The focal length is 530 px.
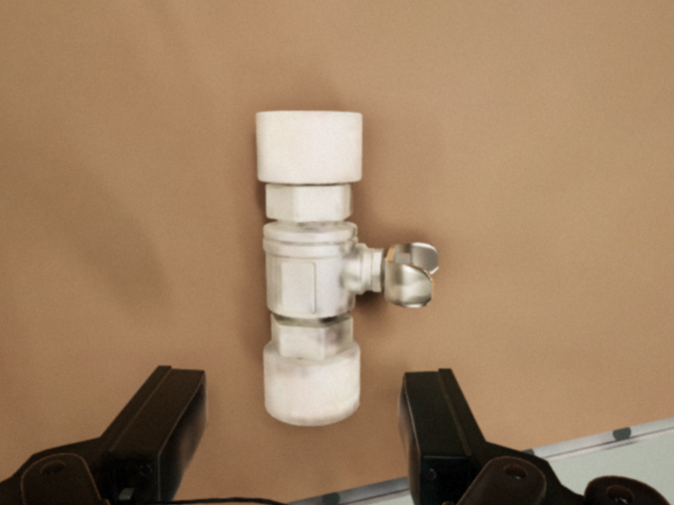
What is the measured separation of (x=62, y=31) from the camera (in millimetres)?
182

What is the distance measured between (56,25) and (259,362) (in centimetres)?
13.8

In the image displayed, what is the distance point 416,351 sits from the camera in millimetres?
203

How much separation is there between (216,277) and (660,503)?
0.495 ft

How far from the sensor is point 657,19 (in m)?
0.18

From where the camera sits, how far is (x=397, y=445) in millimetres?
211

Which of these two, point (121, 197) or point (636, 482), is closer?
point (636, 482)

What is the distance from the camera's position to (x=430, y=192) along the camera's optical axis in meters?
0.19

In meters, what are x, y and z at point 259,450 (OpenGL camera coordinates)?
(-0.031, -0.079, -0.213)

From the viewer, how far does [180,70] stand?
18.4 centimetres

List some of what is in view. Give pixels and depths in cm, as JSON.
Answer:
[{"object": "valve", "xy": [317, 207], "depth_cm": 16.3}]

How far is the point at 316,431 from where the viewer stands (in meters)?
0.21

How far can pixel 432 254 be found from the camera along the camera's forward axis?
188 millimetres

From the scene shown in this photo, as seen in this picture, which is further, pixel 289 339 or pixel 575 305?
pixel 575 305

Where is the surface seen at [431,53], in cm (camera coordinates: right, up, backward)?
(3.2, 6.8, -18.1)

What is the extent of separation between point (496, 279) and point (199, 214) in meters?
0.11

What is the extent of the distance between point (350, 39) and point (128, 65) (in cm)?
7.7
